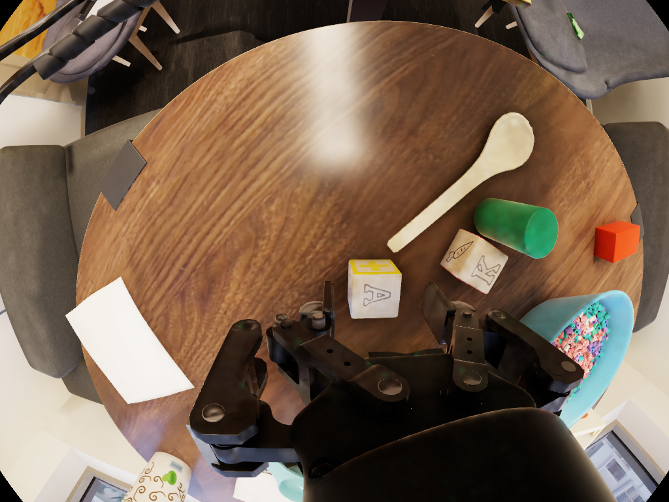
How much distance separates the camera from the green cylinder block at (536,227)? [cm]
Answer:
Maybe 12.3 cm.
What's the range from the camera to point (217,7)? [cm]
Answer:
The depth is 84.5 cm.
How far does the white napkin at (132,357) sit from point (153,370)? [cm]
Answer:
It comes to 2.6 cm.
